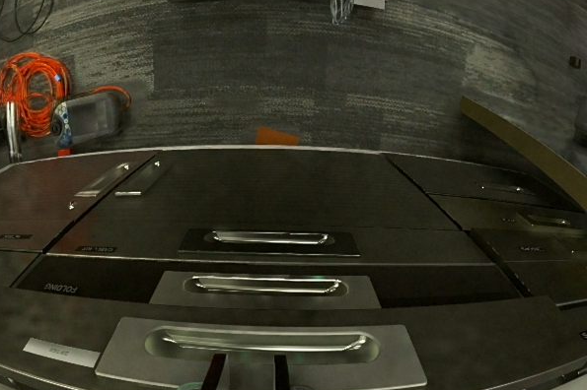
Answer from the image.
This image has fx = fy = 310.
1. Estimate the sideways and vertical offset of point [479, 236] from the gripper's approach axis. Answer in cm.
It's 30.0 centimetres to the right and 4.4 centimetres up in the gripper's frame.
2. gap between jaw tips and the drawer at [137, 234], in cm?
26.8 centimetres from the fingertips.
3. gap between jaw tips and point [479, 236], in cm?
36.7 centimetres from the fingertips.
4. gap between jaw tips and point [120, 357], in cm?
8.3 centimetres from the fingertips.
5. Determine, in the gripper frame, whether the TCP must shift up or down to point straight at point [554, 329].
In gripper coordinates, pointing straight at point [554, 329] requires the gripper to move down.
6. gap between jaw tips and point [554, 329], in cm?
26.2 centimetres from the fingertips.
